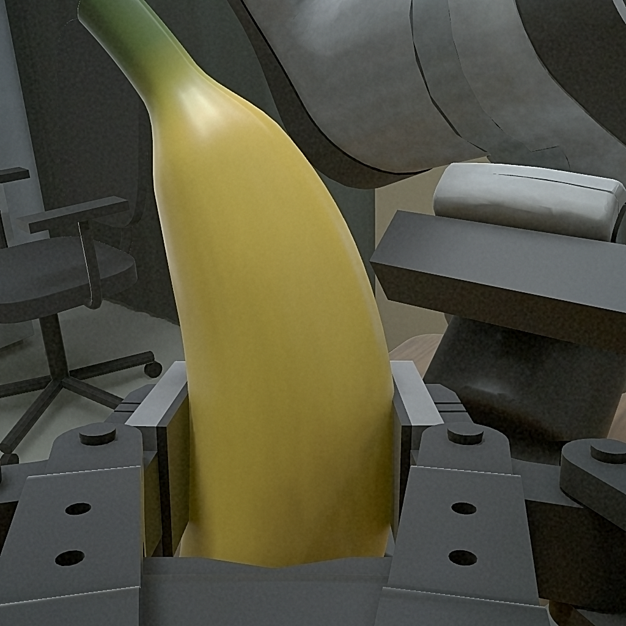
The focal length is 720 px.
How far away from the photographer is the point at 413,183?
73.49 inches

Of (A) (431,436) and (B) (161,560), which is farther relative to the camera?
(A) (431,436)

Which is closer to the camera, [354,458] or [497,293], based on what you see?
[354,458]

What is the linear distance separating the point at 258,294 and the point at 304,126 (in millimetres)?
257

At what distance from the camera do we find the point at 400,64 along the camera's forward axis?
0.292m

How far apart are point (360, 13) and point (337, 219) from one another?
22.6 cm

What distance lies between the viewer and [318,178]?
11.7 centimetres

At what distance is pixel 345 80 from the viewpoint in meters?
0.318

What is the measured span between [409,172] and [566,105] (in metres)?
0.105

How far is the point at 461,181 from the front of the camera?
0.258m

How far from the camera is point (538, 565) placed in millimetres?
96

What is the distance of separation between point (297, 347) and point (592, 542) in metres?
0.047

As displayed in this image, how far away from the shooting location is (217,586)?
0.069 meters

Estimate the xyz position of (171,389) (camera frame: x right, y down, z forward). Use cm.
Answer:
(-2.4, 1.3, 12.5)

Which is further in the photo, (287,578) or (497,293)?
(497,293)

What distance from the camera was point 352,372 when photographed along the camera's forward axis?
0.110 metres

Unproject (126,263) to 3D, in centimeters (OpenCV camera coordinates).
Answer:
(-52.3, -14.0, 203.0)
